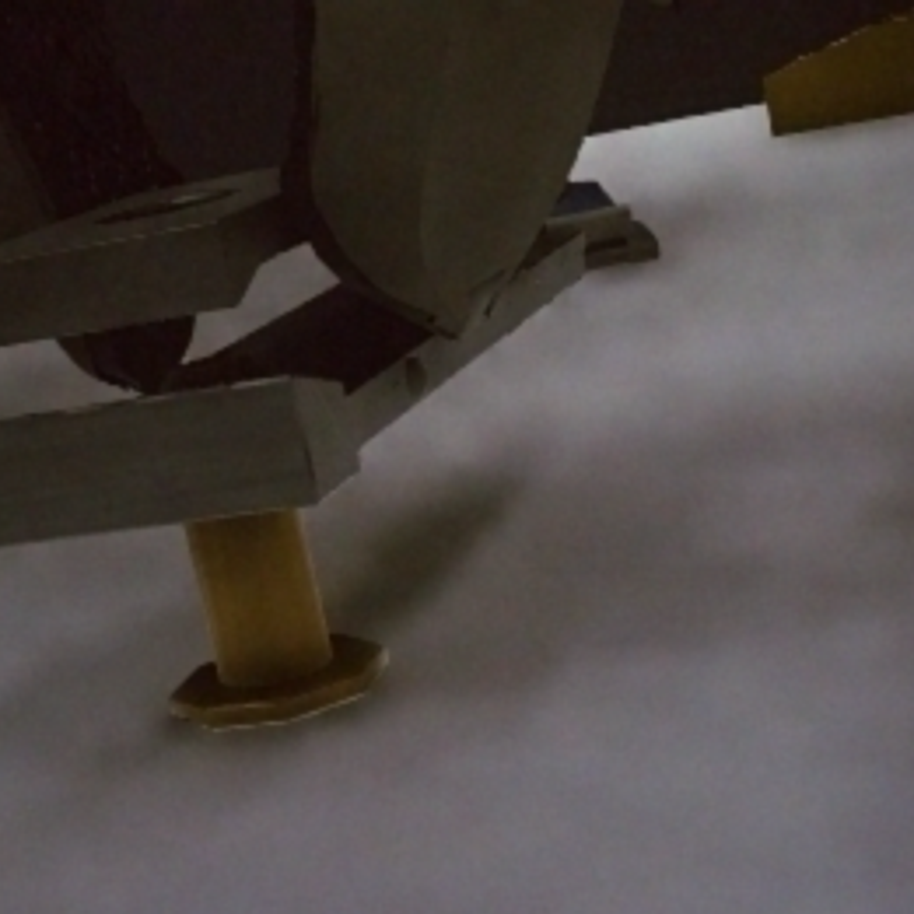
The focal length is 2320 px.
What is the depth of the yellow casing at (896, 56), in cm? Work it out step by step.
Real size ≈ 2.5 cm
Edges: (889, 14), (907, 115)
Size in pixels = sqrt((907 - 889)^2 + (115 - 14)^2) = 103 px
Depth = focal length * real size / size in pixels = 2320 * 2.5 / 103 = 56.3 cm
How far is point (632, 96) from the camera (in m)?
1.681
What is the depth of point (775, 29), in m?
1.635
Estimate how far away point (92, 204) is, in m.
0.208
